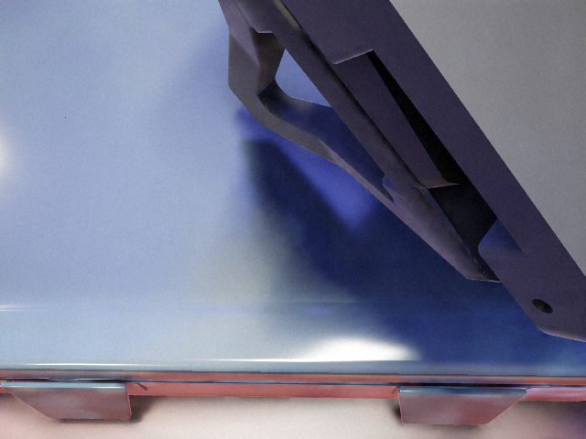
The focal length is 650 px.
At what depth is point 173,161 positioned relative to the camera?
6.37 inches

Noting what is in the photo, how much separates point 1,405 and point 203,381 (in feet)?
0.211

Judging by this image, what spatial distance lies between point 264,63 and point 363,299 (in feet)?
0.187

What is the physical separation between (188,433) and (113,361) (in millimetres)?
42

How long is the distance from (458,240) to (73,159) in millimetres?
105

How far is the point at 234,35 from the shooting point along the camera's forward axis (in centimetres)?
12.0

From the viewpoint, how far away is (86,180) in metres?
0.160

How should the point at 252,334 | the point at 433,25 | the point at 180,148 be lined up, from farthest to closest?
the point at 180,148
the point at 252,334
the point at 433,25

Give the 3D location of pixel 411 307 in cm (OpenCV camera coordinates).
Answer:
(2.6, 2.0, 14.6)

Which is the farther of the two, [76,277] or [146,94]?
[146,94]

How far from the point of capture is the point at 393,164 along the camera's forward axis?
0.089 meters

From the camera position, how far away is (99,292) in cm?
14.8

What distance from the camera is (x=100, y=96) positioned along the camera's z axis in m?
0.170

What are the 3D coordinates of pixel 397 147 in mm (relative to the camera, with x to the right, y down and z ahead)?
(14, -9, 86)

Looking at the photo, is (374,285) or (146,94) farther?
(146,94)

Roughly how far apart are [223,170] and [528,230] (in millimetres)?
105

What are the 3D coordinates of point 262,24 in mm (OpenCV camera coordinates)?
(-4, -26, 85)

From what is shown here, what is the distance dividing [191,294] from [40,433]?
64mm

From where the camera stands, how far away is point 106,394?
0.496 feet

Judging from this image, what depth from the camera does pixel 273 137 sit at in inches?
6.46

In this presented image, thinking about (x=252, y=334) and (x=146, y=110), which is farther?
(x=146, y=110)

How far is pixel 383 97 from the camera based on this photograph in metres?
0.079

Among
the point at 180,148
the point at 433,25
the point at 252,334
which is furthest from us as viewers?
the point at 180,148
